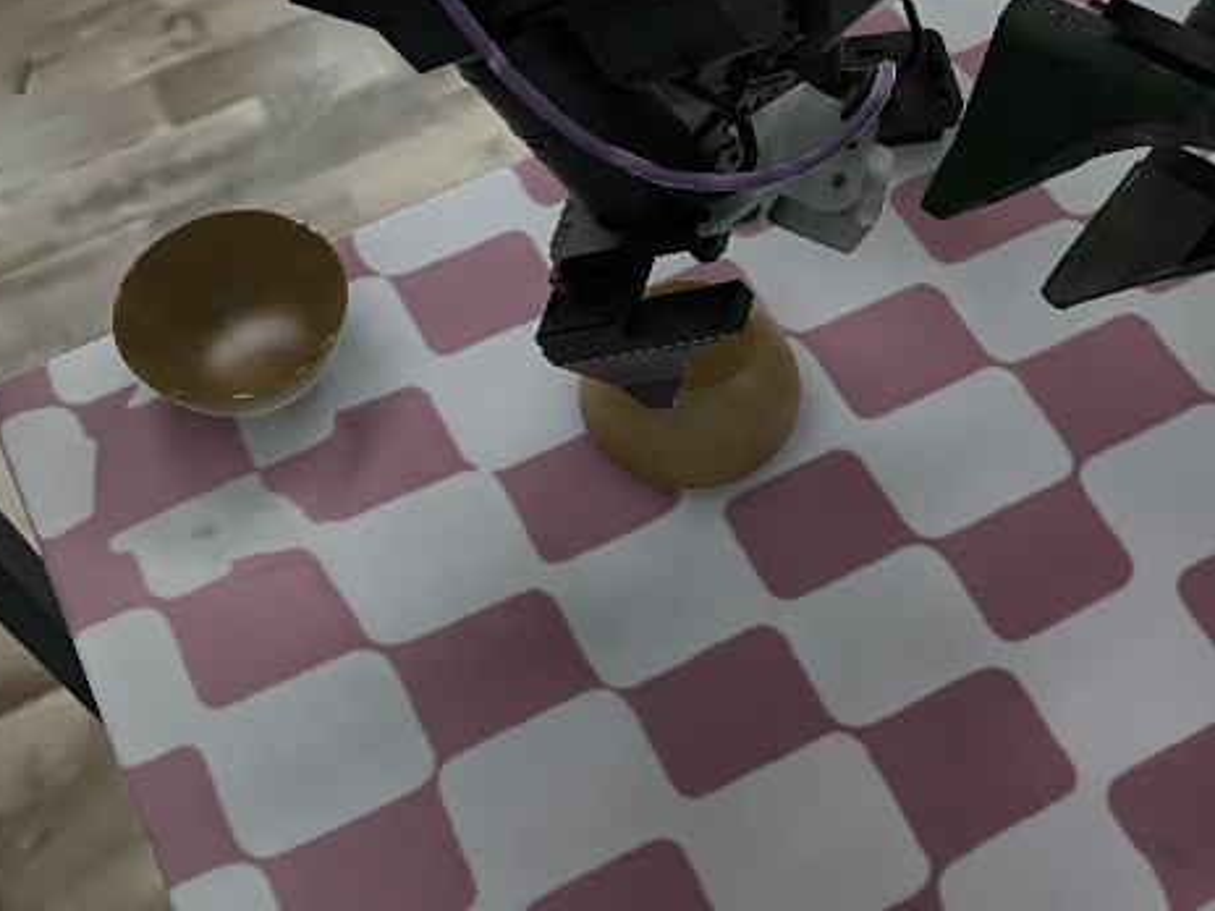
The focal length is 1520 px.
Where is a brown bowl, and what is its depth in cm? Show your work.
Location: (213, 297)
Opposite edges: (112, 312), (347, 312)
Span in the image = 347 - 112 = 235 px
Actual span ≈ 12.1 cm
Distance from the camera = focal length · actual span / span in the image = 1520 · 12.1 / 235 = 78.3 cm
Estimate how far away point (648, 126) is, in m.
0.616
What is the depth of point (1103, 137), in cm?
51.0
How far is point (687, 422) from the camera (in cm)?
74.8
